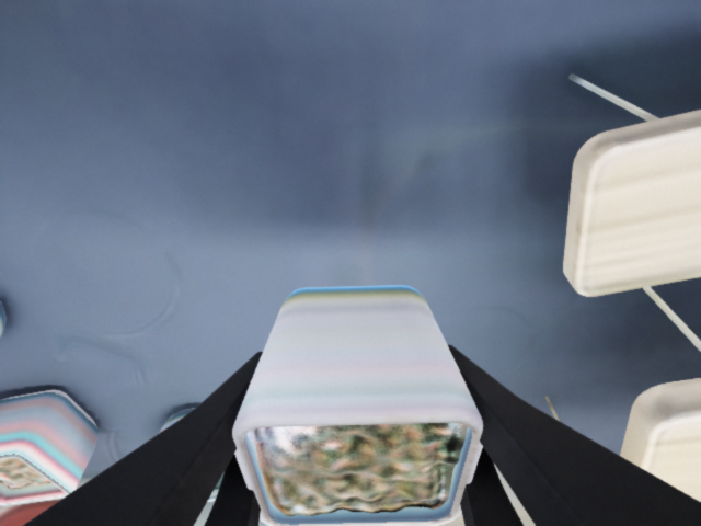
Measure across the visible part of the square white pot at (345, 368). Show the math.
Physical size: about 4.5 cm
Edges: (240, 405), (476, 405)
Size in pixels = 476 - 240 = 236 px
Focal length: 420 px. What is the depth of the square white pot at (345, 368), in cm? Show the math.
Distance from the camera = focal length * physical size / size in pixels = 420 * 4.5 / 236 = 8.0 cm
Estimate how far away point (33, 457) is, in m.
0.232
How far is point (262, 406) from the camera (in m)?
0.078
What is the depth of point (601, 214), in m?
0.122
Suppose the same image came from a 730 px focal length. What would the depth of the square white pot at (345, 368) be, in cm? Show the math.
Distance from the camera = focal length * physical size / size in pixels = 730 * 4.5 / 236 = 13.9 cm
